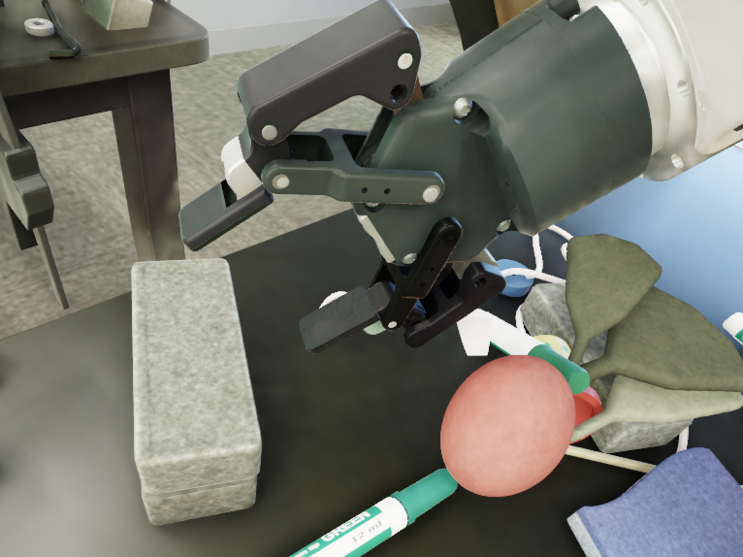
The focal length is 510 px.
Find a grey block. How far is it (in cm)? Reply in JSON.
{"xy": [171, 303], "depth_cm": 27.1}
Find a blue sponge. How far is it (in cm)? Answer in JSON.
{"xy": [681, 546], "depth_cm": 27.1}
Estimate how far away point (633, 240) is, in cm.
50.4
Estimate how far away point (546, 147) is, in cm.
17.6
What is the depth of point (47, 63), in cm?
35.6
